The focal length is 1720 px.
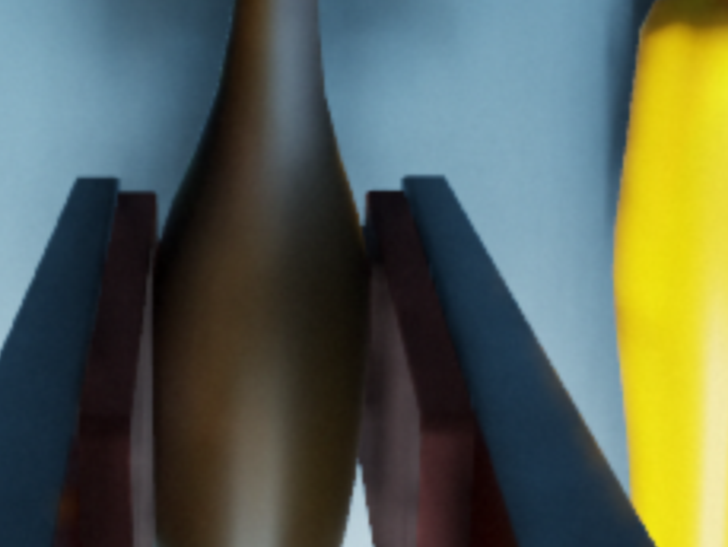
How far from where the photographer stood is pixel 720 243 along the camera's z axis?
0.15 meters

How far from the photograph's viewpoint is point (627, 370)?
0.16 metres

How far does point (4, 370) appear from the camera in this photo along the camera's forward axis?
0.328 ft

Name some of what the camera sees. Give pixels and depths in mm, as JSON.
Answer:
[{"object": "yellow handled screwdriver", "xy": [700, 211], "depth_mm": 146}]

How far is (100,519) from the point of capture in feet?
0.32

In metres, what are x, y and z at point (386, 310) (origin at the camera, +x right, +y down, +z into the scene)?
(0.001, 0.002, 0.118)

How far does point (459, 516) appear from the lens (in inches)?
3.93

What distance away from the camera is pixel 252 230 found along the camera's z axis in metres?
0.12

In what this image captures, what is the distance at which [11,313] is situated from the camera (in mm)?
164

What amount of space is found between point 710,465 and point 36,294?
0.230ft

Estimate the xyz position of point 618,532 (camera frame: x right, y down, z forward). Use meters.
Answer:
(0.012, 0.013, 0.085)

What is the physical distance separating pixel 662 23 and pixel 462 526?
0.06m

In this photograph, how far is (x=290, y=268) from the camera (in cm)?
11.9

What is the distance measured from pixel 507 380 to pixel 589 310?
69 mm
